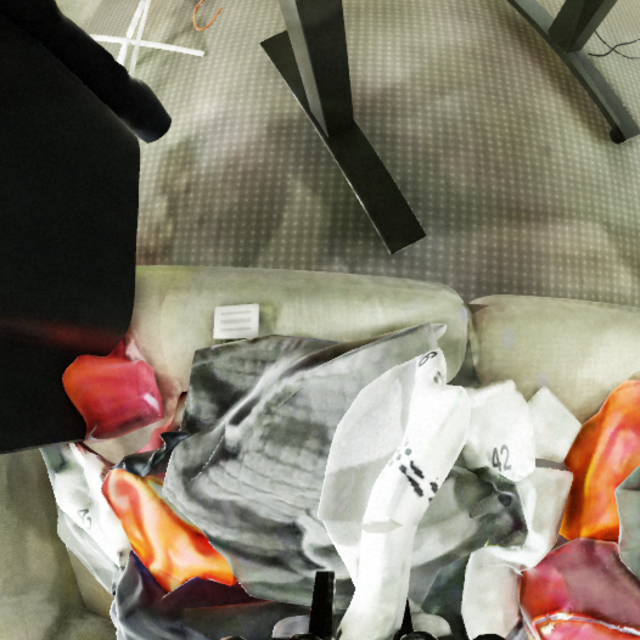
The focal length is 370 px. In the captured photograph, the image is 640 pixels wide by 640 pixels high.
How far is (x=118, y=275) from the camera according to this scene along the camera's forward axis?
1.144ft

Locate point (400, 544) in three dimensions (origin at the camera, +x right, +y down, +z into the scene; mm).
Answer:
(21, 60, 85)

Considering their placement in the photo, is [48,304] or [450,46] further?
[450,46]

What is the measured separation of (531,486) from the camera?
0.854 ft

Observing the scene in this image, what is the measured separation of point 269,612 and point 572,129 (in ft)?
3.754

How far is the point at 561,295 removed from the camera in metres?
0.741

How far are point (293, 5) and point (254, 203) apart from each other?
510mm

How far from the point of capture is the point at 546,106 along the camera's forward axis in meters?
0.745

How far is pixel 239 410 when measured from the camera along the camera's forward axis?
26.9 centimetres

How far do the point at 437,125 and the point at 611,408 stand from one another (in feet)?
2.468

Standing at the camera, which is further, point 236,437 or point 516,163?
point 516,163

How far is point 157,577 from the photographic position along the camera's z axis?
0.237 meters

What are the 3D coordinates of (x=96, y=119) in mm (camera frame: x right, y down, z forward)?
(-234, -205, 297)

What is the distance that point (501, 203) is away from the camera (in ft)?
2.504

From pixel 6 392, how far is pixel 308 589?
30.2 centimetres

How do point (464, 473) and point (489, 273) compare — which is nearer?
point (464, 473)

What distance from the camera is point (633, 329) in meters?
0.317
